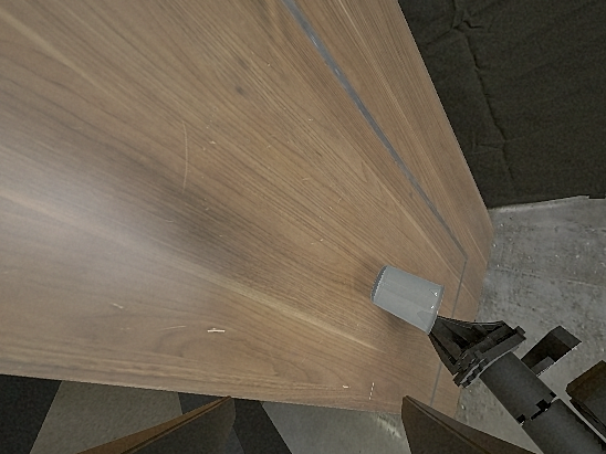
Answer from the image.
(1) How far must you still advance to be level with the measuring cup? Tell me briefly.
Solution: Approx. 8.1 inches.
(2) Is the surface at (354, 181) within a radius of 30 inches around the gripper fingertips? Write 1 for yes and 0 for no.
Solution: 1
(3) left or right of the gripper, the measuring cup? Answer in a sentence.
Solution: Pretty sure it's right.
